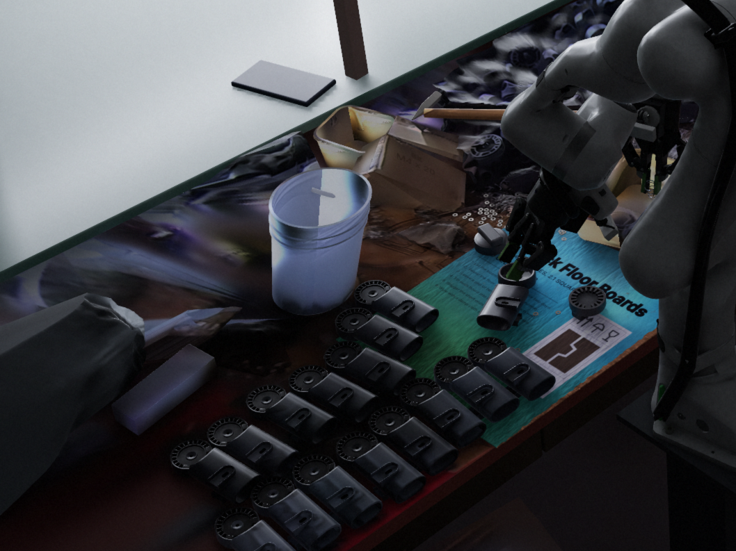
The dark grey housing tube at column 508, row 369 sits 2.47 metres from the camera.
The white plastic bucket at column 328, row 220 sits 2.77 metres from the camera.
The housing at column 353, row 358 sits 2.56 metres from the camera.
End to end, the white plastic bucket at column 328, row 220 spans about 0.25 metres.
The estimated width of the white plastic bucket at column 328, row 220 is 0.15 metres.
